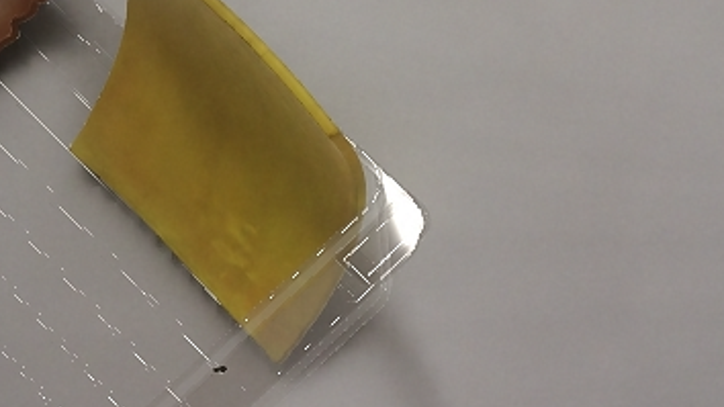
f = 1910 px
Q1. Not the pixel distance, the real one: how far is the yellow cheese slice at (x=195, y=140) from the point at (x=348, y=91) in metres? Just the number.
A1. 0.044

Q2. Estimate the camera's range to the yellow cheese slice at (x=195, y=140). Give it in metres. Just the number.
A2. 0.440

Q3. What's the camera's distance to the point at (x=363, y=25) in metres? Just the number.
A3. 0.470

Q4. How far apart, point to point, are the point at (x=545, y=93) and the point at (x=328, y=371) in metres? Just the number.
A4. 0.084

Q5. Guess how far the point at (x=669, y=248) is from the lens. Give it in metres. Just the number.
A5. 0.429

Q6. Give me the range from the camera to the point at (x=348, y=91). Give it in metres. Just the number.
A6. 0.463

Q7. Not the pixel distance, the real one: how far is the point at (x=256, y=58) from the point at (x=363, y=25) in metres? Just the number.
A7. 0.084

